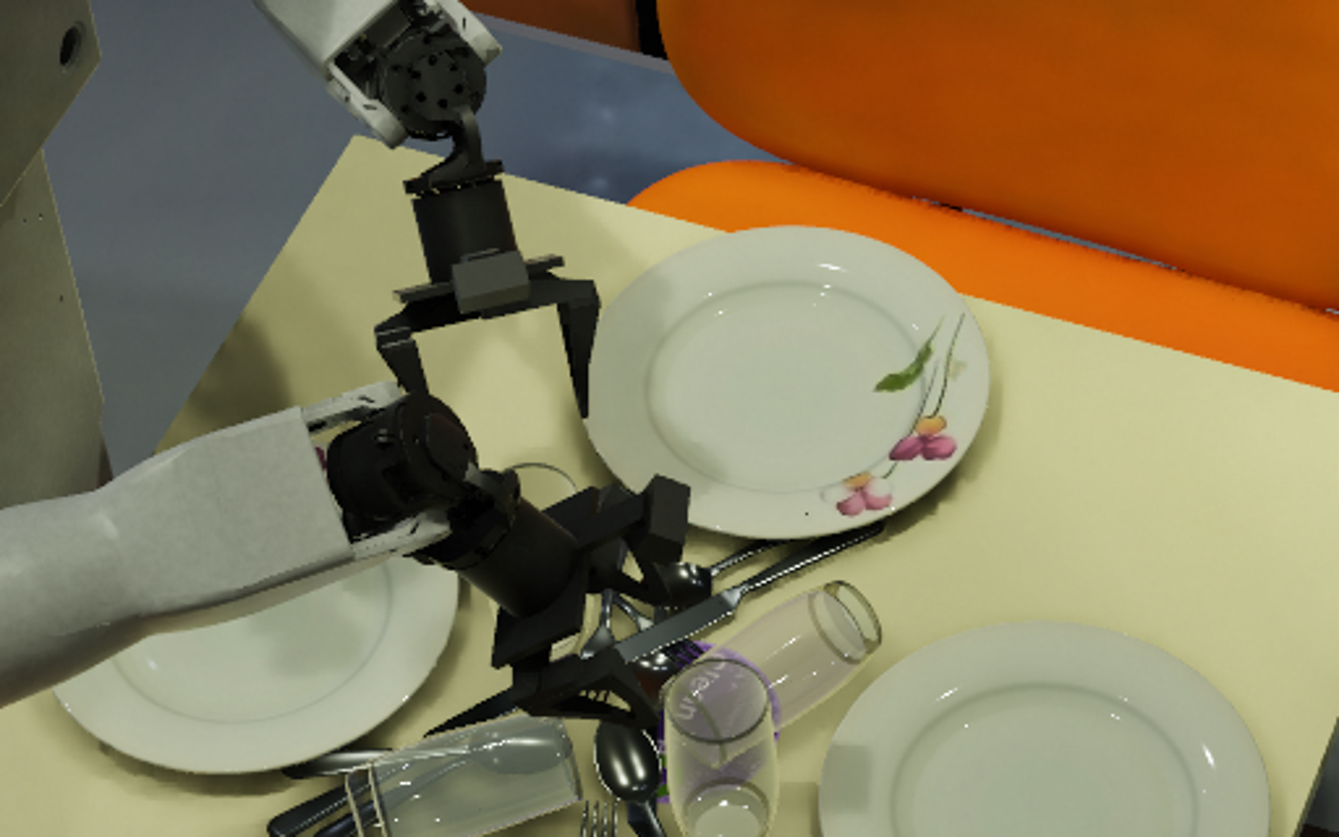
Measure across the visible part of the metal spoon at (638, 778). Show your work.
Physical span ≈ 3.7 cm
Opposite edges: (601, 781), (661, 777)
Span in pixels = √((661 − 601)² + (781 − 777)²) = 60 px
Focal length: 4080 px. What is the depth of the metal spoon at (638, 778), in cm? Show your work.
Distance from the camera = focal length × physical span ÷ span in pixels = 4080 × 3.7 ÷ 60 = 251.6 cm
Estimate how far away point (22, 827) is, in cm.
253.2
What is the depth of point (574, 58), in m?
4.05
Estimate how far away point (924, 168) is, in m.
3.18
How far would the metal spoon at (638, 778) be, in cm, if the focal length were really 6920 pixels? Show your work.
Distance from the camera = focal length × physical span ÷ span in pixels = 6920 × 3.7 ÷ 60 = 426.7 cm
